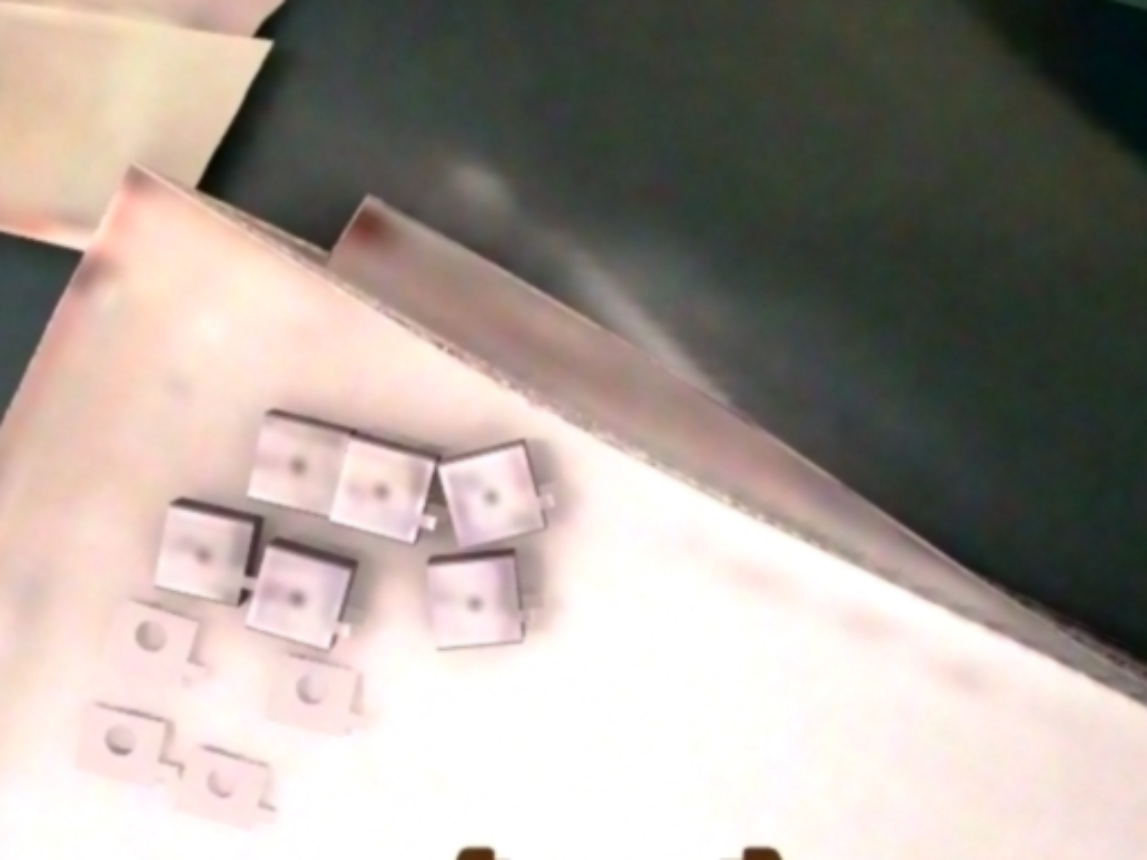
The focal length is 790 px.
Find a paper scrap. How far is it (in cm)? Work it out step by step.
Pixel: (27, 154)
Edge pixels: (58, 244), (92, 13)
Size in pixels = √((92 − 58)² + (244 − 13)²) = 233 px
True size ≈ 5.8 cm
Distance = focal length × true size / size in pixels = 790 × 5.8 / 233 = 19.7 cm
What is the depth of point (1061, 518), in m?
0.203
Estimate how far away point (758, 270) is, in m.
0.201
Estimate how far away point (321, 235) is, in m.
0.206
